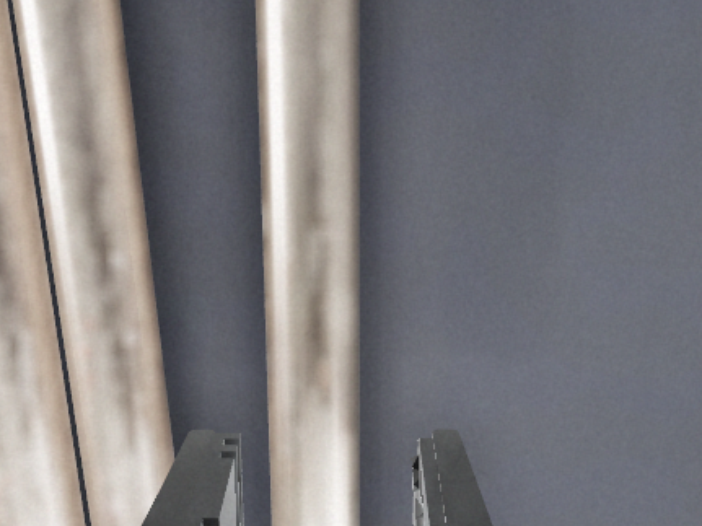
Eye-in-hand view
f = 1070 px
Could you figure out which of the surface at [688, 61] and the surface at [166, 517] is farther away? The surface at [688, 61]
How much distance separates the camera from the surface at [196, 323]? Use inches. 6.5 inches
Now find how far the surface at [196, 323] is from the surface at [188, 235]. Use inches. 0.6 inches
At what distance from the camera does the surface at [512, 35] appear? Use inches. 6.0 inches
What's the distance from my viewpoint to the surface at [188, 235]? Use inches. 6.4 inches
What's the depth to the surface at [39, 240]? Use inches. 6.1 inches
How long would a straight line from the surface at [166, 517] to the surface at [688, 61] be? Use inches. 3.8 inches
